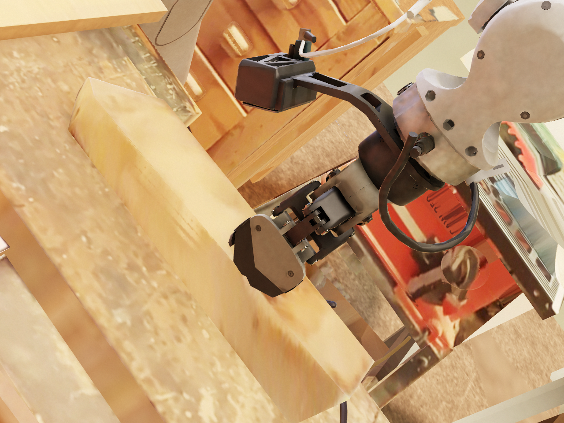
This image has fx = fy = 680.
- What distance separates the long wooden block located at (174, 177) from the camera? Tell me briefly.
- Its depth is about 22.2 in.
- Compute the depth of point (267, 297) in camera coordinates. Tell me briefly.
- It's 21.7 in away.
- How far off is point (122, 109) from whoever took this picture? Tell me briefly.
- Estimated at 22.5 in.
- Camera distance of point (512, 85)? Tell me briefly.
- 15.5 in from the camera.
- Determine whether point (140, 137) or point (360, 192) is closer to the camera. Tell me briefly.
- That's point (360, 192).
- Estimate how far from the lens point (226, 179) is. Tell me briefly.
- The depth is 23.4 in.
- Compute the depth of point (165, 228) in camera coordinates. Tell me briefly.
- I'd estimate 22.3 in.
